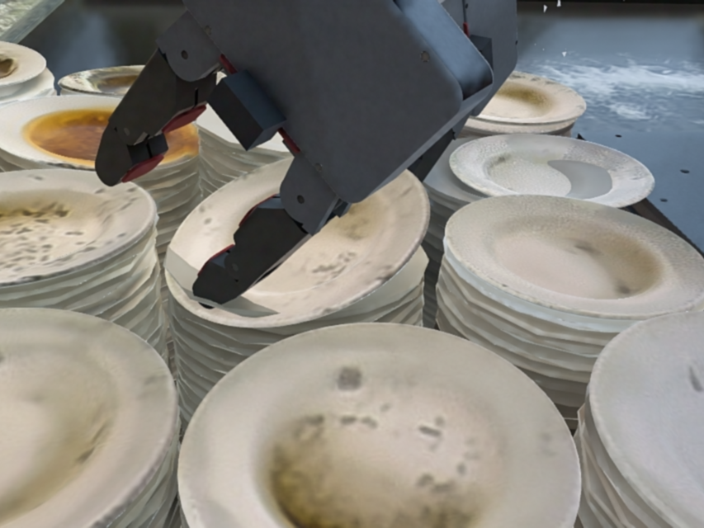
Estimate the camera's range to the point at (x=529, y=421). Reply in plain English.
Roughly 18.5 inches.
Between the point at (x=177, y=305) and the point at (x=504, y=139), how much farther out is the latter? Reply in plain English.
It's 12.9 inches farther away.
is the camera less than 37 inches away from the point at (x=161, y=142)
Yes
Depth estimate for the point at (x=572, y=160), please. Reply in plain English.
Roughly 36.5 inches.
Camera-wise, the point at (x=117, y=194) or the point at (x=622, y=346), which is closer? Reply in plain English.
the point at (x=622, y=346)
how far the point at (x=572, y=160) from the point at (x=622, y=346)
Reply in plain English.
Roughly 18.3 inches.
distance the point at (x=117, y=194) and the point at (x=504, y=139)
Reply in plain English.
19.3 inches or so.
